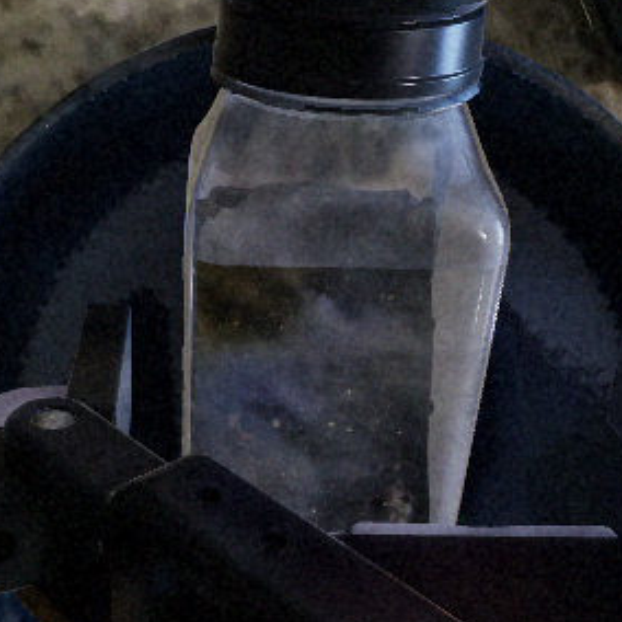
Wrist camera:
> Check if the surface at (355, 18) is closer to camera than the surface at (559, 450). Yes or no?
yes
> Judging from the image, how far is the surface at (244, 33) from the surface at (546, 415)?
14.4 cm
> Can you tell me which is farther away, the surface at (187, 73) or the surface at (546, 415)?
the surface at (546, 415)
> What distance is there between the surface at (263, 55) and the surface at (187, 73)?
5.5 cm
